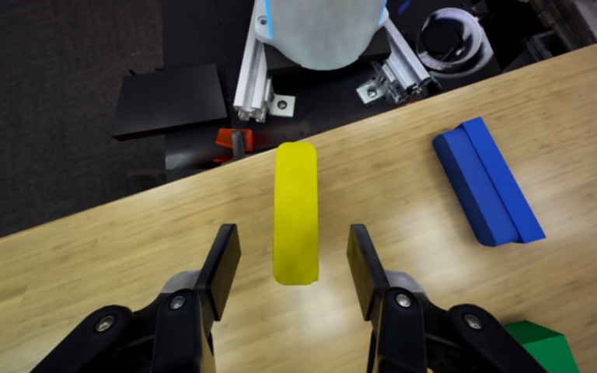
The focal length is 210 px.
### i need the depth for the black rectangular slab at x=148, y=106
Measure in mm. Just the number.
331

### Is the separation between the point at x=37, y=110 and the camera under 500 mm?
nope

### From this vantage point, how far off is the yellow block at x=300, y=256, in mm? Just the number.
130

